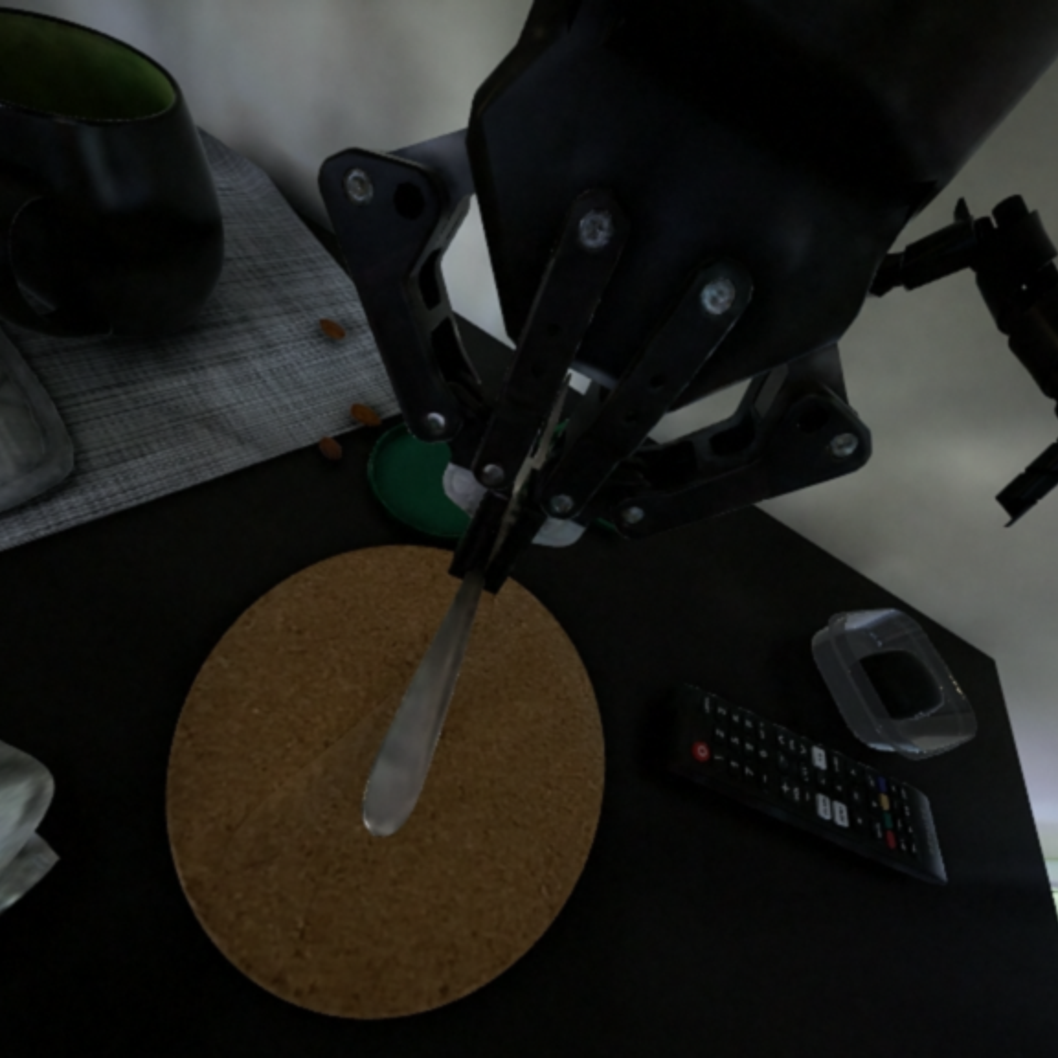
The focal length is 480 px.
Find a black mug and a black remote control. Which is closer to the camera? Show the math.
Black mug: at (114, 173), depth: about 19.8 cm
Black remote control: at (697, 746), depth: about 23.8 cm
Depths: 19.8 < 23.8
Answer: black mug
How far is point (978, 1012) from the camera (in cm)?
24.2
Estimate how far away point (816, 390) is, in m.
0.10
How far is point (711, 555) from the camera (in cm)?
34.7
